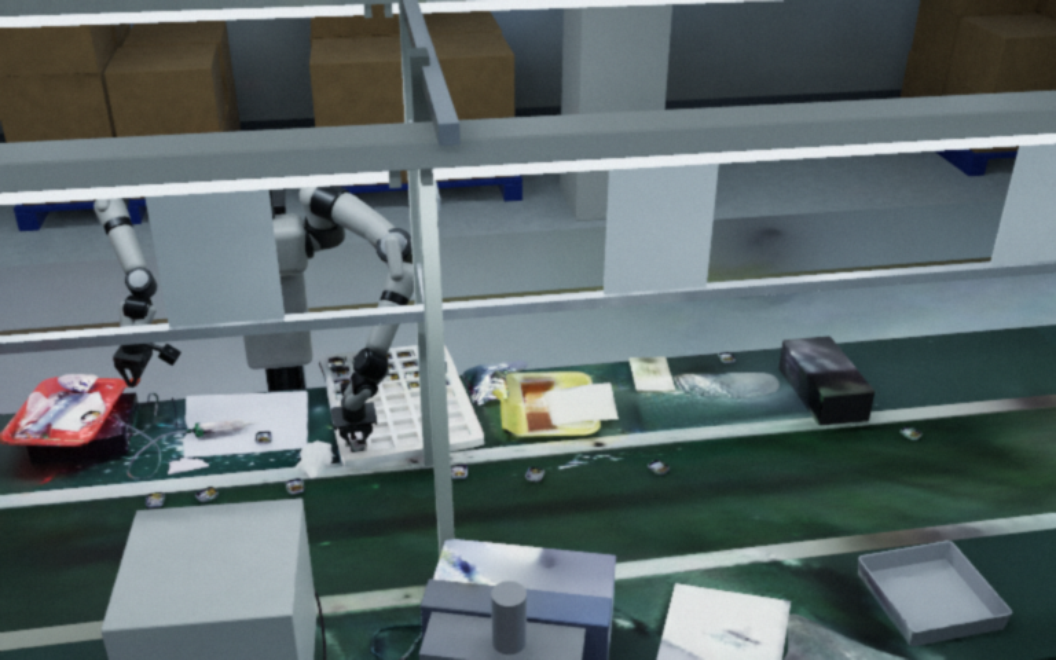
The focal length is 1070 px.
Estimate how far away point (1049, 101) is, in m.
1.578
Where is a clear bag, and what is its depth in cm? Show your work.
Position in the image: (714, 385)
Edge pixels: (678, 385), (779, 385)
Size in pixels = 779 - 678 = 101 px
Physical size ~ 27.2 cm
Distance from the camera = focal length * physical size / size in pixels = 1070 * 27.2 / 101 = 288.2 cm
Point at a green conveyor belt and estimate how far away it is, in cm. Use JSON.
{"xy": [854, 481], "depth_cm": 253.1}
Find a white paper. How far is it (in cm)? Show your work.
Position in the image: (579, 402)
Edge pixels: (547, 406), (614, 400)
Size in pixels = sqrt((614 - 547)**2 + (406 - 400)**2) = 67 px
Physical size ~ 17.3 cm
Distance from the camera = focal length * physical size / size in pixels = 1070 * 17.3 / 67 = 276.3 cm
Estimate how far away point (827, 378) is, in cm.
274.2
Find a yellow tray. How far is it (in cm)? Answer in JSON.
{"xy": [578, 378], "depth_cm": 288.7}
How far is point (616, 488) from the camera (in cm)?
250.4
